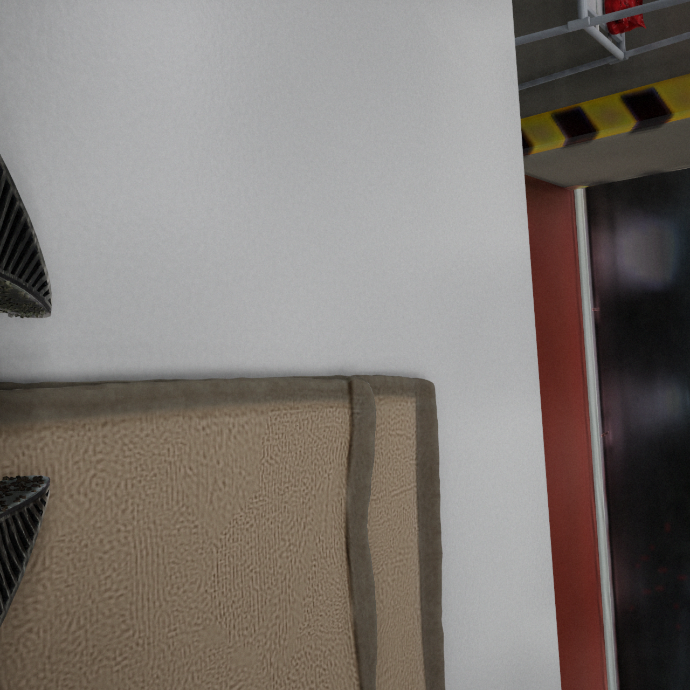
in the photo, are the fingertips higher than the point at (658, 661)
Yes.

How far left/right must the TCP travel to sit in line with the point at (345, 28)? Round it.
Right: 8 centimeters.

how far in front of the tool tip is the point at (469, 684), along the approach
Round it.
24 centimeters.

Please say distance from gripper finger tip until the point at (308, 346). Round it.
14 centimeters.

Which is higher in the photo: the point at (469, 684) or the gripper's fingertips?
The gripper's fingertips.

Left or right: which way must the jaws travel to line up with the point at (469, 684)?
Right.

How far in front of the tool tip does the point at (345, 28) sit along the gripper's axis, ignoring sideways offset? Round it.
15 centimeters.

